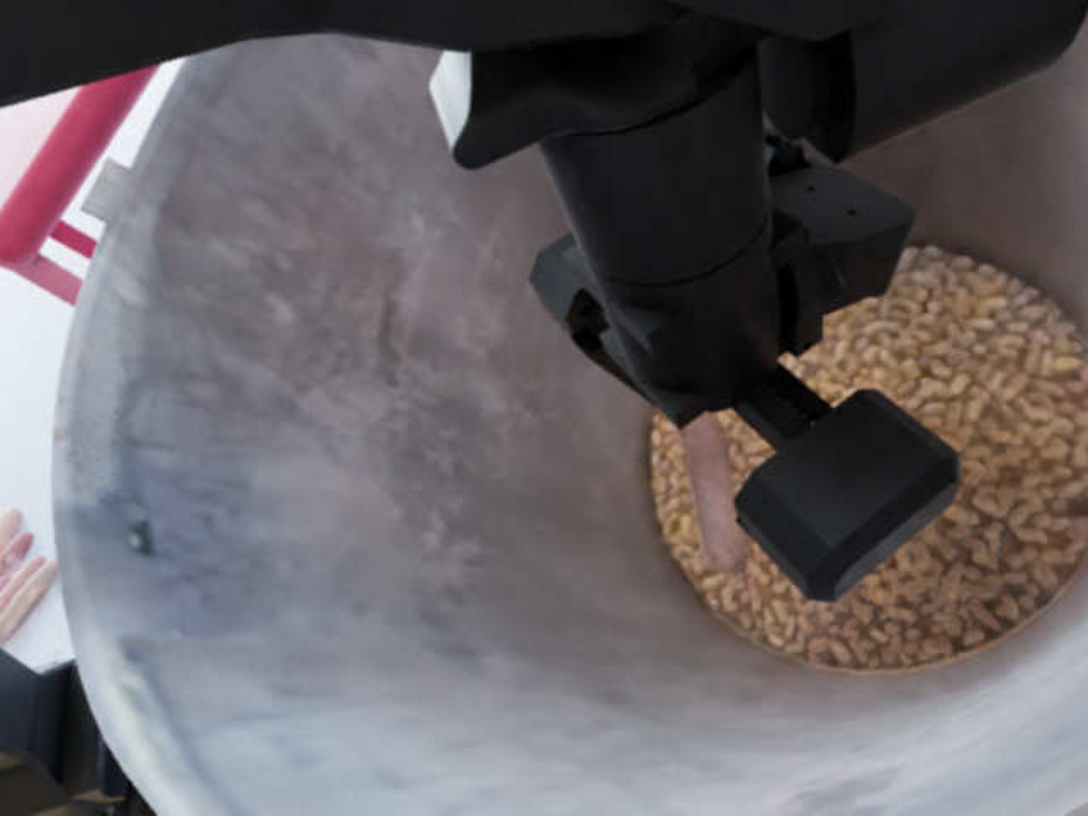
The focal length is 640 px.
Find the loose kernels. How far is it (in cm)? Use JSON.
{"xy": [1082, 415], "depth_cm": 32.0}
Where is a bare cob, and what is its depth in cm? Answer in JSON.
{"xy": [719, 483], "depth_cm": 39.8}
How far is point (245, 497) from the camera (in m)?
0.188
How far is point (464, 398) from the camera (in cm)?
29.8
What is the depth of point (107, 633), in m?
0.130
